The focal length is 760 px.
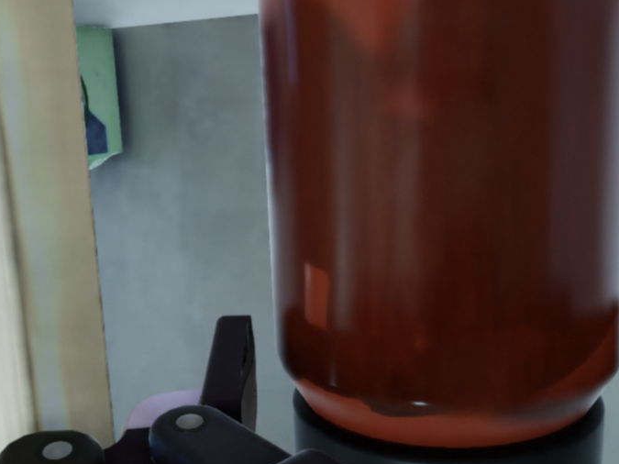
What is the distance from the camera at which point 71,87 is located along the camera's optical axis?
5.00 inches

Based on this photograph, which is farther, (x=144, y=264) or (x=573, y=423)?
(x=144, y=264)

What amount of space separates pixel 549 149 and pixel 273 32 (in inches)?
2.06

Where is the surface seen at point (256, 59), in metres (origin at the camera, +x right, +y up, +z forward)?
(-0.030, 0.099, 0.435)

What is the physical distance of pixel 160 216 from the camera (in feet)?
1.613

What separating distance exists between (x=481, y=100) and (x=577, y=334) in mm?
44

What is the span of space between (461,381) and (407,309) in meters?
0.015

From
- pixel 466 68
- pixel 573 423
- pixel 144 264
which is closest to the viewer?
pixel 466 68

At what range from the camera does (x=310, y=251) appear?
0.135 meters

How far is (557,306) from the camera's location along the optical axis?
127mm

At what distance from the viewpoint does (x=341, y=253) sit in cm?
13.0

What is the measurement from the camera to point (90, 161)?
47.0 cm

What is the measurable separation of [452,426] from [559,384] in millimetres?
20

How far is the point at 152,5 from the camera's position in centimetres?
36.9

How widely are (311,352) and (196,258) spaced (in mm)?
351

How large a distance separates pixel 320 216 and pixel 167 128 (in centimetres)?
36.1

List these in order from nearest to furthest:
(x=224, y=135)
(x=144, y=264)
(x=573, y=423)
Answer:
(x=573, y=423) < (x=224, y=135) < (x=144, y=264)

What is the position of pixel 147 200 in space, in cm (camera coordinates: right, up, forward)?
(-10.6, 2.1, 49.5)

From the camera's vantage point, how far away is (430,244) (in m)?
0.123

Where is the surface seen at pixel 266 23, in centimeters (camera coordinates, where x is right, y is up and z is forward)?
(-0.8, 3.8, 13.9)

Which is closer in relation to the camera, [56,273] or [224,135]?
[56,273]

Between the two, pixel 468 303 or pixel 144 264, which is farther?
pixel 144 264

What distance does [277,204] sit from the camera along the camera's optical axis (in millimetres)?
144
